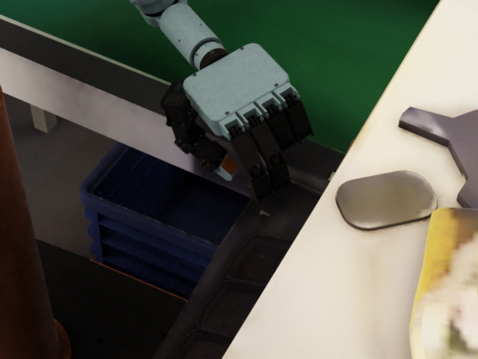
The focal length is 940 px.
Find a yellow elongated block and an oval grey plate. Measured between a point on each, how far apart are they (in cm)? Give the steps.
Yellow elongated block: at (455, 253), depth ≈ 46.2 cm
Oval grey plate: at (404, 197), depth ≈ 50.2 cm
Gap in the image plane ≈ 3.5 cm
Depth gap = 50.2 - 46.2 = 4.0 cm
Total distance = √(gap in the image plane² + depth gap²) = √(3.5² + 4.0²) = 5.3 cm
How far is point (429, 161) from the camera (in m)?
0.526
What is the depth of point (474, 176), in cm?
51.2
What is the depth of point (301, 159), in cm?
120.8
